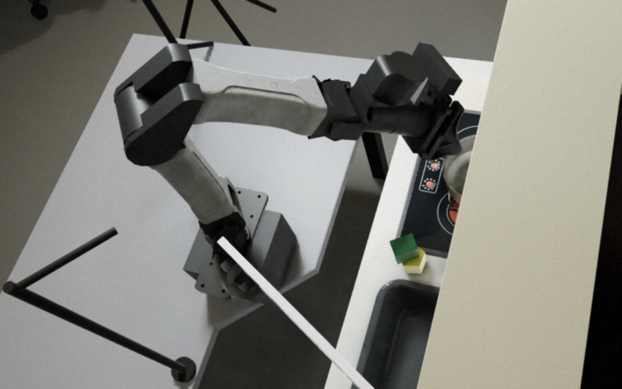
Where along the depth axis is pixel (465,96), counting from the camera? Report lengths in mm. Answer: ~1094 millimetres
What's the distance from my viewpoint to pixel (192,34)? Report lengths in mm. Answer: ~2081 millimetres
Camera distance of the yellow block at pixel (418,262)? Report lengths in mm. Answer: ~936 millimetres
